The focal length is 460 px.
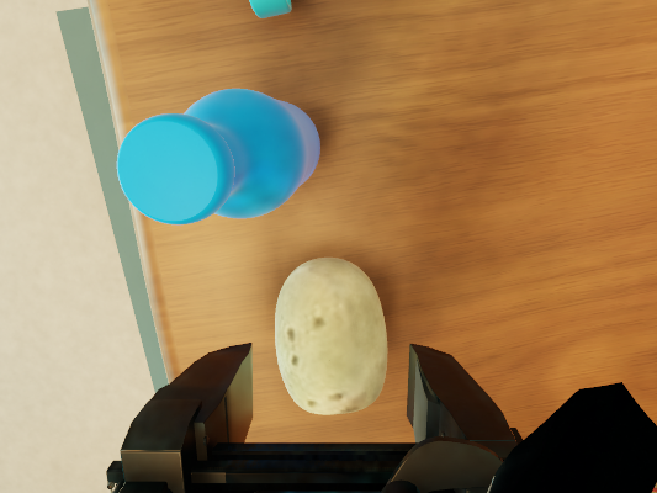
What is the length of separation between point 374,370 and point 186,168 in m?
0.113

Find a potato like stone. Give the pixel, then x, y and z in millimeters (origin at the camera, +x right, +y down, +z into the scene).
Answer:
[312,305], at (-5, 20, 155)

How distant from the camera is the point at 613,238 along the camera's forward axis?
177 mm

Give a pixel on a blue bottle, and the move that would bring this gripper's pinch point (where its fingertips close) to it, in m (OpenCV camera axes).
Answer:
(237, 164), offset (-0.018, -0.057, -0.066)

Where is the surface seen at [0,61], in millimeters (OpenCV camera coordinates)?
(-588, -333, 855)

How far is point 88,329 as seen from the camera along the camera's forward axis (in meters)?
0.979

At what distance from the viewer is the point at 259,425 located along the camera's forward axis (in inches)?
8.11

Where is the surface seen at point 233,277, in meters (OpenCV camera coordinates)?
(-0.038, 0.013, 0.189)

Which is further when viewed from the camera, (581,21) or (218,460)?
(581,21)

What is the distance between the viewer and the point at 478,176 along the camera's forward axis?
17.4 cm

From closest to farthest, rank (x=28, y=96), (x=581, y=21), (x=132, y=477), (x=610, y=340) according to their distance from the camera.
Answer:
1. (x=132, y=477)
2. (x=581, y=21)
3. (x=610, y=340)
4. (x=28, y=96)

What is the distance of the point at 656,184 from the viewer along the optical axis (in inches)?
6.74

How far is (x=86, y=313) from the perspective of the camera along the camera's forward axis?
38.20 inches

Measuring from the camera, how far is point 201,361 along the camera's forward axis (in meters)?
0.135

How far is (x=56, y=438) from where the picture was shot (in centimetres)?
104.9

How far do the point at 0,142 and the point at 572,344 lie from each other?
1.030 metres

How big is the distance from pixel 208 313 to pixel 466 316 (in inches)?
4.21

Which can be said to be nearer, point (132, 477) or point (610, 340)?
point (132, 477)

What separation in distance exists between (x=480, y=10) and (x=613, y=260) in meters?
0.109
